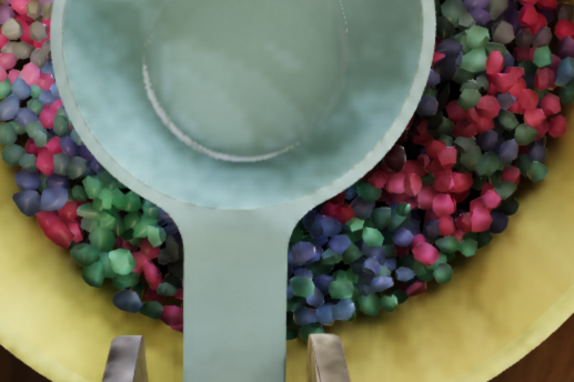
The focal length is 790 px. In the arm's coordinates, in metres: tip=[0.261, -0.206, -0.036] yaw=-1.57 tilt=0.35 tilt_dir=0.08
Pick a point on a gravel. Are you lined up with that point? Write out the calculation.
Gravel: pixel (67, 151)
Going straight down, the gripper lands at: (228, 363)
Offset right in the picture: about -0.041 m
Offset up in the picture: about 0.044 m
Picture right, in the arm's axes = (cos(yaw), sin(yaw)) = (cos(-1.57), sin(-1.57)) = (0.001, -1.000)
Picture up, in the arm's axes = (-sin(yaw), cos(yaw)) = (1.000, 0.001)
Move = offset right * picture right + offset up * picture up = -0.041 * (0.001, -1.000) + 0.044 * (1.000, 0.001) = (0.044, 0.041) m
Goal = tip + move = (0.261, -0.206) + (0.044, 0.041) = (0.305, -0.165) m
Length of the move = sqrt(0.044^2 + 0.041^2) = 0.060 m
Lined up (within 0.02 m)? 0.060 >= 0.02, so no
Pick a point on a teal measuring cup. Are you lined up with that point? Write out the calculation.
Teal measuring cup: pixel (328, 73)
Going straight down, the gripper lands at: (228, 363)
Offset right in the picture: about 0.024 m
Offset up in the picture: about 0.064 m
Picture right, in the arm's axes = (cos(yaw), sin(yaw)) = (cos(-1.57), sin(-1.57)) = (0.001, -1.000)
Picture up, in the arm's axes = (-sin(yaw), cos(yaw)) = (1.000, 0.001)
Move = offset right * picture right + offset up * picture up = 0.024 * (0.001, -1.000) + 0.064 * (1.000, 0.001) = (0.064, -0.024) m
Goal = tip + move = (0.261, -0.206) + (0.064, -0.024) = (0.325, -0.230) m
Length of the move = sqrt(0.064^2 + (-0.024)^2) = 0.068 m
Lined up (within 0.02 m)? 0.068 >= 0.02, so no
